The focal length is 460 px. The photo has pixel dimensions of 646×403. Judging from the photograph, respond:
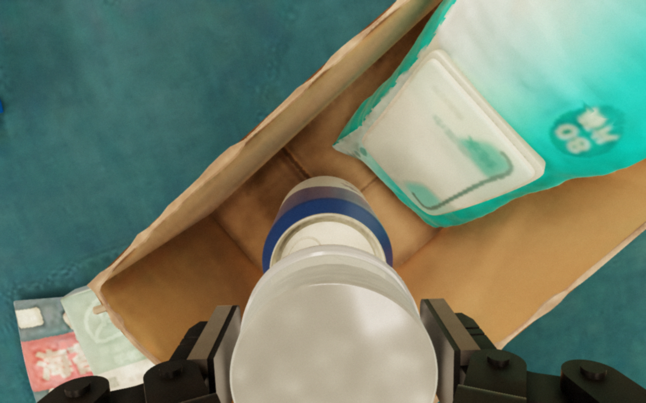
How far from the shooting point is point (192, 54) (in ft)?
1.011

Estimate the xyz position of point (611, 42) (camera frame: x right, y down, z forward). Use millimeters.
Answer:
(94, -52, 148)

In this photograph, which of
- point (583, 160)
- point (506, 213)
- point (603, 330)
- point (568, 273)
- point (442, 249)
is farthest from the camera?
point (603, 330)

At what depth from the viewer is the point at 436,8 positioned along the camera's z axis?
30.1 centimetres

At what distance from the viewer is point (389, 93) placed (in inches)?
8.94

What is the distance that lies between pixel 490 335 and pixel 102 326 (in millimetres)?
245

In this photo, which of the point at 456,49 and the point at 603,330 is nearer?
the point at 456,49

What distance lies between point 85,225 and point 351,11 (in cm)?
23.8

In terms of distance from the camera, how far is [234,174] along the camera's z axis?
224 millimetres

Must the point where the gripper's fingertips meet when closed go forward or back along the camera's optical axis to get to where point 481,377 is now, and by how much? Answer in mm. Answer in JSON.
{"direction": "back", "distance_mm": 50}

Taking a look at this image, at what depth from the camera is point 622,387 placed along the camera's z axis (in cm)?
9.3

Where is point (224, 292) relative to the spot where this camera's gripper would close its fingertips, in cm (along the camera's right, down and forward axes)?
(-6.1, 1.2, 12.2)

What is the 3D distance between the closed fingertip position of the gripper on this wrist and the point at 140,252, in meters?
0.103

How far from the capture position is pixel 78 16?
0.303m

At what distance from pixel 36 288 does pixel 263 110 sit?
0.695ft

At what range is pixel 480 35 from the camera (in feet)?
0.541

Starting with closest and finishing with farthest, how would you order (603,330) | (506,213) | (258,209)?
(506,213) → (258,209) → (603,330)

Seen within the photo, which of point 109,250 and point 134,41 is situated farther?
point 109,250

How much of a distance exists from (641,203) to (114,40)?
1.039 feet

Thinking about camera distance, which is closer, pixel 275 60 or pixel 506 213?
pixel 506 213

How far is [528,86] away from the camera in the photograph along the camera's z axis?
0.537 ft

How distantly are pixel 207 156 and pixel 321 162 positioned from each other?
80 mm

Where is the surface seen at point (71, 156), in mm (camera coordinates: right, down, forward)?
(-175, -31, 319)

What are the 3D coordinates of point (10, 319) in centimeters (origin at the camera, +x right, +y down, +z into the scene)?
(-23.1, 8.7, 33.8)

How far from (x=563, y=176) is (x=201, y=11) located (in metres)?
0.243

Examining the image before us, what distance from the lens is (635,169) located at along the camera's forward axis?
0.217 metres

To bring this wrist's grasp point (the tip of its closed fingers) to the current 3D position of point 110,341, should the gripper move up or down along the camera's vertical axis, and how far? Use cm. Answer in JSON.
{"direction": "down", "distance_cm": 5.2}
